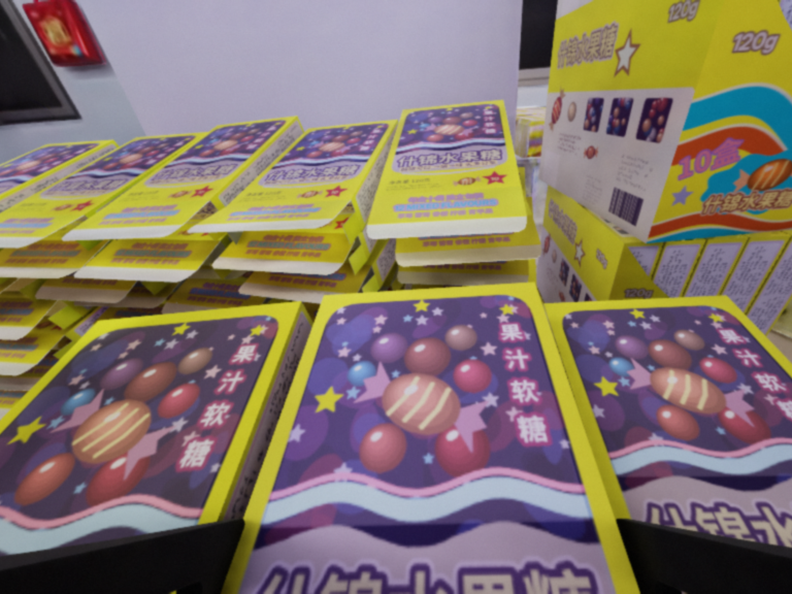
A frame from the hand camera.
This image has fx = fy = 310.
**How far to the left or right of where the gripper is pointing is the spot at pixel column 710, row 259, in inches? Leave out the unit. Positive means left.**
-7.9

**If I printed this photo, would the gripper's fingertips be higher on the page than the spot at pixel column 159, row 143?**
no

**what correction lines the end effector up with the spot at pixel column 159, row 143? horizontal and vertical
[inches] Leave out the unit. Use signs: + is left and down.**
[11.4, -10.2]

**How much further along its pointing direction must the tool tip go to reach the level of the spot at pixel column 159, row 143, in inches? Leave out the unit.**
8.2

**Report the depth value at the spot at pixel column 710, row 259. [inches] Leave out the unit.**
8.9

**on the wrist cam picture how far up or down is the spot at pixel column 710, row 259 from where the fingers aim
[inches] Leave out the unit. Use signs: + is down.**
-4.4

